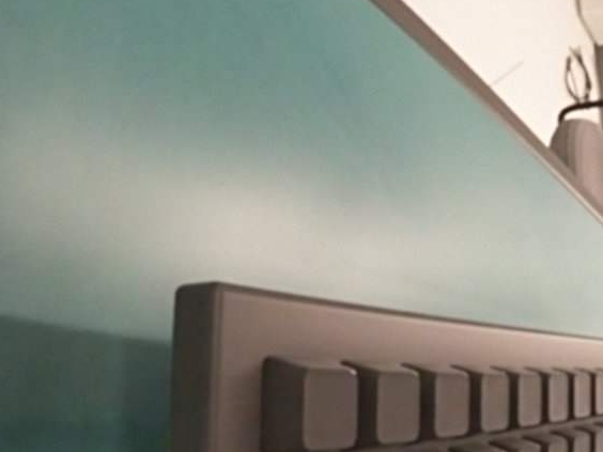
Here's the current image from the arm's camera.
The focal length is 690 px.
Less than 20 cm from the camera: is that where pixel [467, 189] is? Nope
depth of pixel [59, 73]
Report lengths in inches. 5.1 in
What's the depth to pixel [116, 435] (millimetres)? 134 mm
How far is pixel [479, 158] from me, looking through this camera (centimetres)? 30.3 cm
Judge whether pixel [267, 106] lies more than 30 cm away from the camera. Nope
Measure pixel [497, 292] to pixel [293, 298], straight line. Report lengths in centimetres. 21.3 cm
